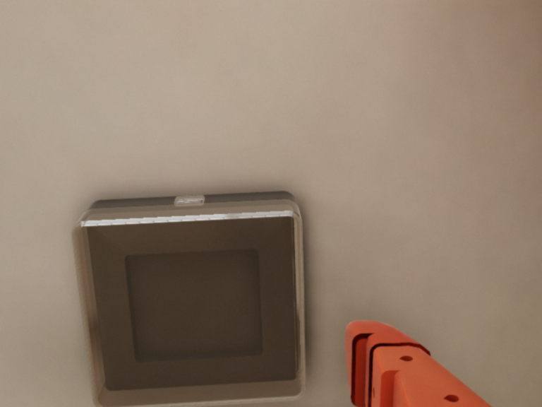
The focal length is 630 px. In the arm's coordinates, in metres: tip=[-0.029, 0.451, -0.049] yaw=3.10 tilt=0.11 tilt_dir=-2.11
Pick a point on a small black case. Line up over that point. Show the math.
Small black case: at (186, 277)
Going straight down, the gripper lands at: (257, 278)
Offset right in the picture ≈ -0.014 m
Offset up in the picture ≈ 0.000 m
Picture right, in the arm's axes = (cos(yaw), sin(yaw)) = (cos(3.10), sin(3.10)) = (-0.999, 0.042)
Picture up, in the arm's axes = (-sin(yaw), cos(yaw)) = (-0.042, -0.999)
Move = offset right × picture right + offset up × picture up = -0.014 × (-0.999, 0.042) + 0.000 × (-0.042, -0.999) = (0.014, -0.001) m
Goal = tip + move = (-0.029, 0.451) + (0.014, -0.001) = (-0.015, 0.450) m
Distance to move = √(0.014² + (-0.001)²) = 0.014 m
Lined up already (within 0.02 m)? 0.014 < 0.02, so yes
